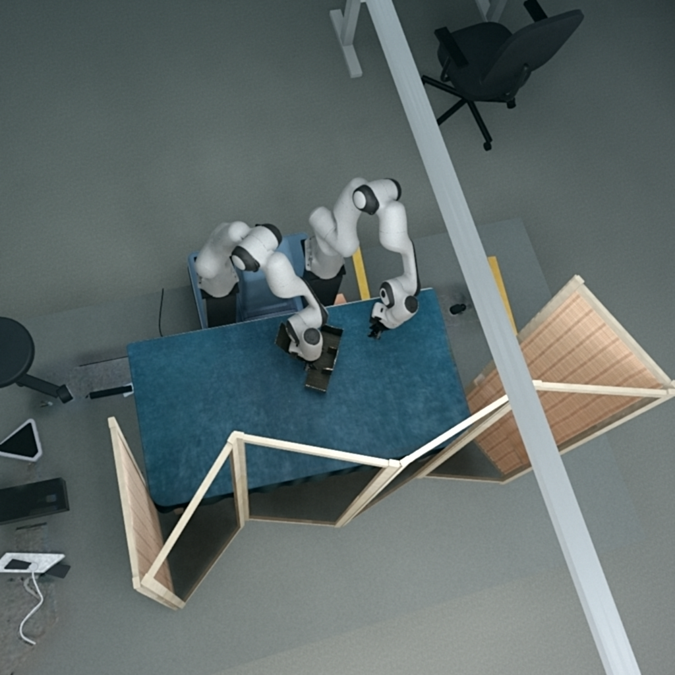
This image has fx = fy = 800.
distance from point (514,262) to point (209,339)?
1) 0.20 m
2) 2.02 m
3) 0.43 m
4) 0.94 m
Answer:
2
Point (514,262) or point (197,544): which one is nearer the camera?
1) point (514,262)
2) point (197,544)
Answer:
2
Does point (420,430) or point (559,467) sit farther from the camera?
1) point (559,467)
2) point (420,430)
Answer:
2
